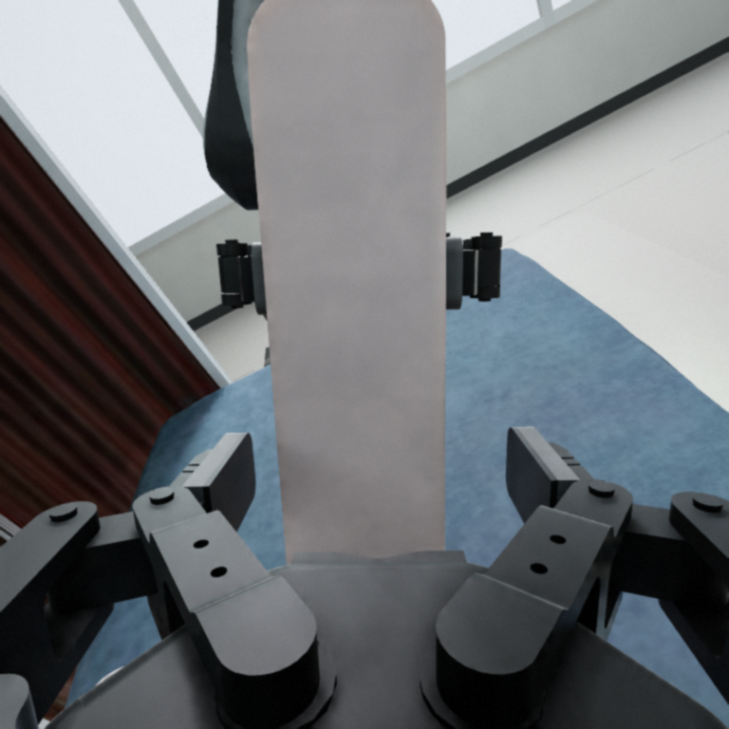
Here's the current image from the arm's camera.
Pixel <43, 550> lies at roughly 3 inches from the camera.
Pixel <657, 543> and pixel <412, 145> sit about 4 inches from each other.
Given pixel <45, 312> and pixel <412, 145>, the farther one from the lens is pixel <45, 312>.
